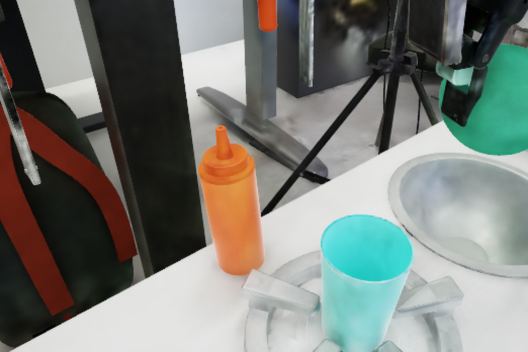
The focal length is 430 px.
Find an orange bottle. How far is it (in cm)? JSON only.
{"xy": [236, 238], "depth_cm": 28.1}
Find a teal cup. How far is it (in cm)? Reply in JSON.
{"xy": [361, 281], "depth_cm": 20.3}
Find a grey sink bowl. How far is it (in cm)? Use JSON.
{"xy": [495, 215], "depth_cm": 43.8}
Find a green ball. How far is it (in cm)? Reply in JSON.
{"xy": [504, 117], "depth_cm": 22.9}
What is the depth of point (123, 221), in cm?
70.8
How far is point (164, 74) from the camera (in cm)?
45.1
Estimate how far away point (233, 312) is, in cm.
27.7
